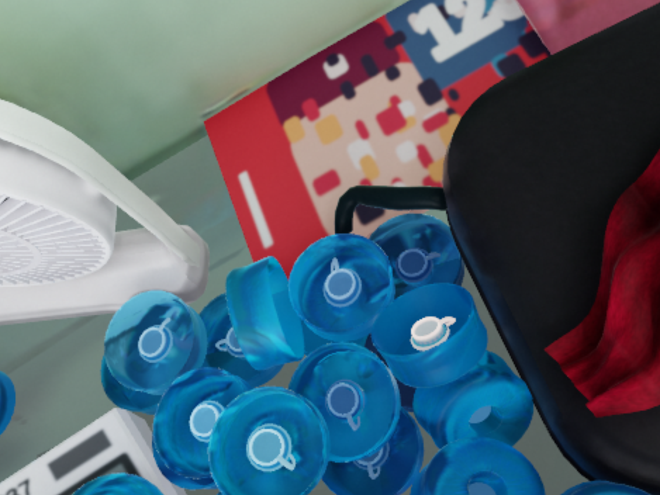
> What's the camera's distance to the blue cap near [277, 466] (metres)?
0.329 m
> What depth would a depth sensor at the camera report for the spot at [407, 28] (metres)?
0.468 m
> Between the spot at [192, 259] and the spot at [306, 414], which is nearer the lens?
the spot at [306, 414]
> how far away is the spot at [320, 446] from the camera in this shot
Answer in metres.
0.341 m
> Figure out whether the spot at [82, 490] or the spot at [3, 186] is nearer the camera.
the spot at [3, 186]
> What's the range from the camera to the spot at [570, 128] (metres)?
0.328 m
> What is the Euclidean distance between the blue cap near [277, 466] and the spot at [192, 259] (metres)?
0.147 m
